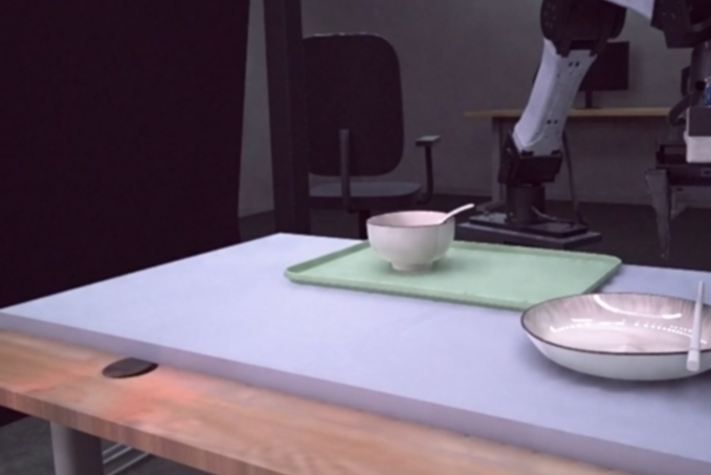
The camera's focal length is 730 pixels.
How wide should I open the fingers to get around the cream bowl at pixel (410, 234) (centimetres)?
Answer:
The cream bowl at pixel (410, 234) measures 10.8 cm across.
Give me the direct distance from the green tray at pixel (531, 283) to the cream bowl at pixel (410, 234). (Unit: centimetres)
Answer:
A straight line from the green tray at pixel (531, 283) to the cream bowl at pixel (410, 234) would be 15.8 cm long.
